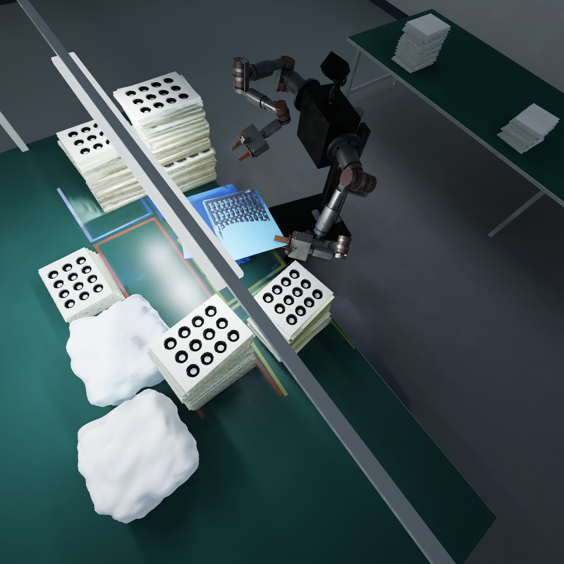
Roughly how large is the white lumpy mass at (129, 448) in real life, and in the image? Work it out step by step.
Physical span ≈ 40.5 cm
Edges: (109, 412), (160, 502)
Span in the image = √((160 − 109)² + (502 − 412)²) = 103 px
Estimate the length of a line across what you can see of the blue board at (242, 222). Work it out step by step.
Physical span ≈ 26.7 cm
Edges: (216, 234), (269, 212)
Span in the image = √((269 − 216)² + (234 − 212)²) = 57 px
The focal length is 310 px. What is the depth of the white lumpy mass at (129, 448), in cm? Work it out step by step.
Distance = focal length × physical span ÷ span in the image = 310 × 40.5 ÷ 103 = 121.9 cm
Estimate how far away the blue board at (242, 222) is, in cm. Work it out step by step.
Distance = focal length × physical span ÷ span in the image = 310 × 26.7 ÷ 57 = 145.2 cm
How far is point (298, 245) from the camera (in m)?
1.312
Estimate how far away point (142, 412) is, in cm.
120.9
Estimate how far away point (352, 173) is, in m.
1.389
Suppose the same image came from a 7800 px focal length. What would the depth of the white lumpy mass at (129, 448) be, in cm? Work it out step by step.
Distance = focal length × physical span ÷ span in the image = 7800 × 40.5 ÷ 103 = 3067.0 cm
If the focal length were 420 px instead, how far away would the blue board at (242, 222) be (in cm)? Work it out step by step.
Distance = focal length × physical span ÷ span in the image = 420 × 26.7 ÷ 57 = 196.7 cm
